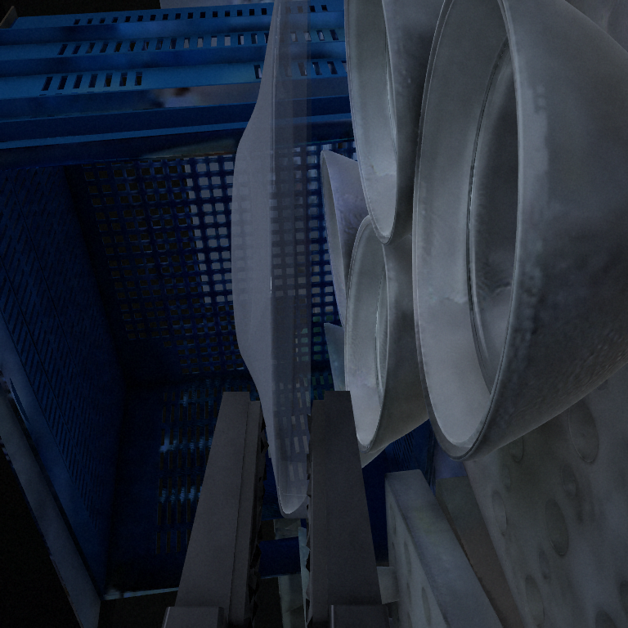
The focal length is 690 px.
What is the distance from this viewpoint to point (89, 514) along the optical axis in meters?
0.833

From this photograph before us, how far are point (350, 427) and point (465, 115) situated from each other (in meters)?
0.133

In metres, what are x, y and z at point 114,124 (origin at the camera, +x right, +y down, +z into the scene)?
(-0.150, -0.142, 0.518)

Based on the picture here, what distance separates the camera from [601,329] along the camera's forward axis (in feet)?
0.432

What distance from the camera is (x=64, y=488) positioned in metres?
0.741

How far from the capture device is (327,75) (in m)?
0.602

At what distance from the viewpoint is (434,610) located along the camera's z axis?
0.492 metres

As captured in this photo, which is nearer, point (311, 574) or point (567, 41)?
point (311, 574)

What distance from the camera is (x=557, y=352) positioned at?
0.128 m

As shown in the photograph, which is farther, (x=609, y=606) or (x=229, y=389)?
(x=229, y=389)

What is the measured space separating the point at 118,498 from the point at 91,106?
1.937 feet

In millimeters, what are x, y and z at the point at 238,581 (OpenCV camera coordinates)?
(-10, 36, 93)

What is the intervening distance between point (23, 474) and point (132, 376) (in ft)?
1.500

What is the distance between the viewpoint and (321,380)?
1220 mm

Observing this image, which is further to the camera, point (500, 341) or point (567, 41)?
point (500, 341)

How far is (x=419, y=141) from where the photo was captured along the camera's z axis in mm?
223

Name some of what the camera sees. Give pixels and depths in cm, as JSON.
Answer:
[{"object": "tray", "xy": [423, 585], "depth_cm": 52.1}, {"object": "blue plastic crate", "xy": [90, 531], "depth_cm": 82.2}]

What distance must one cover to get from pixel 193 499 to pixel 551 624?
0.654 m
